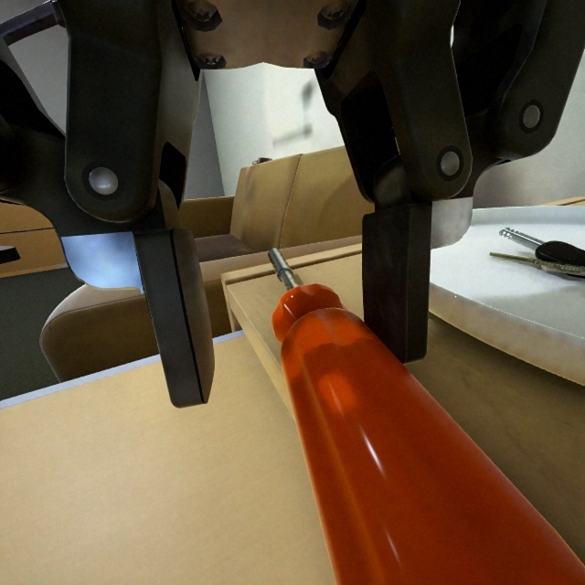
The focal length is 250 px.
**distance camera the orange screwdriver at column 438, row 517**
2.9 centimetres

**Range to the spot at pixel column 136, row 380?**
14.9 centimetres

**How far from the camera would you say the spot at pixel column 137, row 560 is?**
7.7 centimetres

**How far is the orange screwdriver at column 438, row 517 to the spot at pixel column 354, row 311?**
10.5 centimetres

**Let me know the depth of the spot at pixel column 120, row 565.**
7.7 centimetres

**When you look at this photo, can you tell me which of the two, the spot at pixel column 188, row 548 or the keys at column 555, row 261, is positioned farther away from the camera that took it?**
The keys at column 555, row 261

**Is the spot at pixel column 354, row 311 at less than 20 centimetres from the camera?**
Yes

